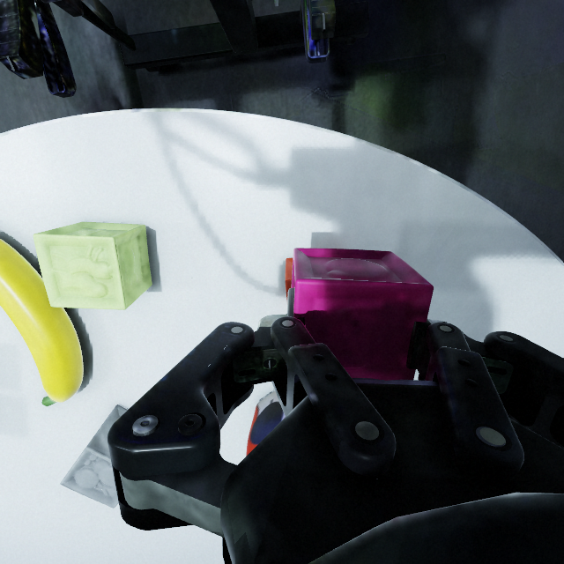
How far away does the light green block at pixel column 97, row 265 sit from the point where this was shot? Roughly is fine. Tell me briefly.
The camera is 9 inches from the light green block at pixel column 97, row 265.
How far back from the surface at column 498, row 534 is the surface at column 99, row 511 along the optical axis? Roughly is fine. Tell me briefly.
The gap is 14 inches.
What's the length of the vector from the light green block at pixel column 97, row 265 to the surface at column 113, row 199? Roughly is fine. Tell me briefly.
Straight line: 3 inches.
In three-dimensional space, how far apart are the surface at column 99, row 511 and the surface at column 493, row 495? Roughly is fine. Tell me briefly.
~18 inches
